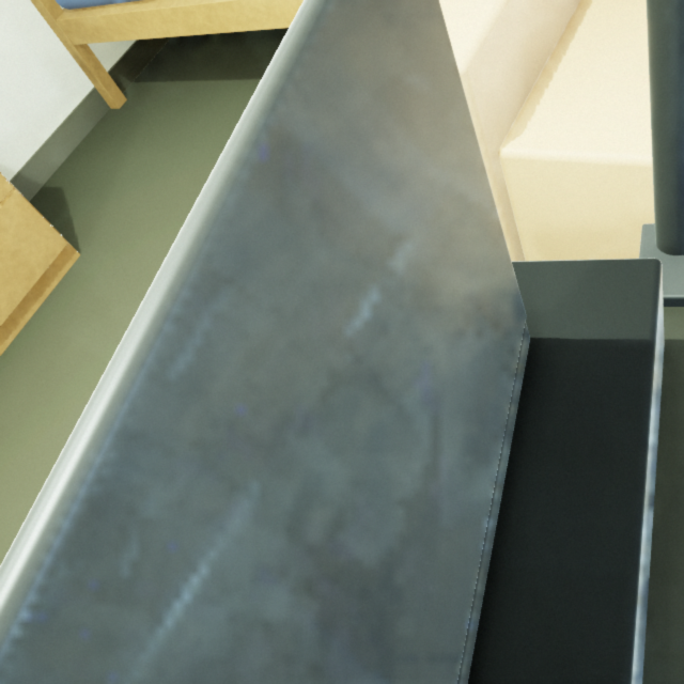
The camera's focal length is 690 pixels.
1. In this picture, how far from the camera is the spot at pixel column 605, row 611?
Roughly 30.2 cm
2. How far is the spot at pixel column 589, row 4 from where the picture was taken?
Roughly 132.7 cm
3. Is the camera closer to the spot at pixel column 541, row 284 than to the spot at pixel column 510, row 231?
Yes
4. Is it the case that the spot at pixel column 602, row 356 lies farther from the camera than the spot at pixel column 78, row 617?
Yes
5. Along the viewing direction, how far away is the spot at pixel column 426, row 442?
Roughly 24.3 cm
